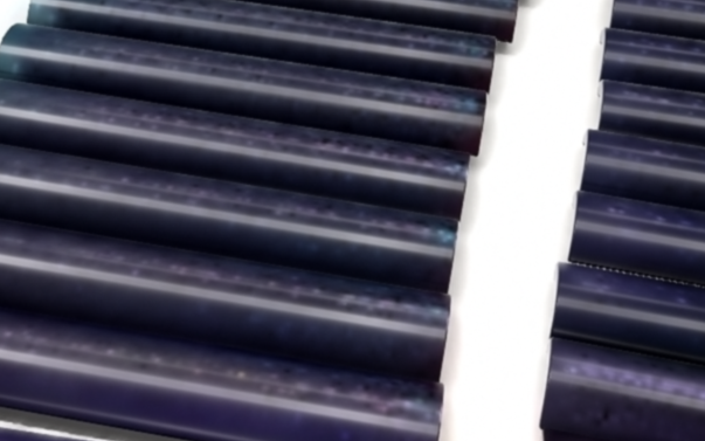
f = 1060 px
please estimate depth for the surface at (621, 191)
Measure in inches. 10.2 inches
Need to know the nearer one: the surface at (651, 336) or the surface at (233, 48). The surface at (651, 336)
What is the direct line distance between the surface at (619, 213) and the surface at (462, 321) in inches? 1.8 inches
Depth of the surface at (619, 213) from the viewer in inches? 9.8 inches
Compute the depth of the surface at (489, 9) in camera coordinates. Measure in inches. 11.8 inches
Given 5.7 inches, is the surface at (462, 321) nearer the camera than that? No
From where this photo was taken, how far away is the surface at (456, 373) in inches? 9.0 inches
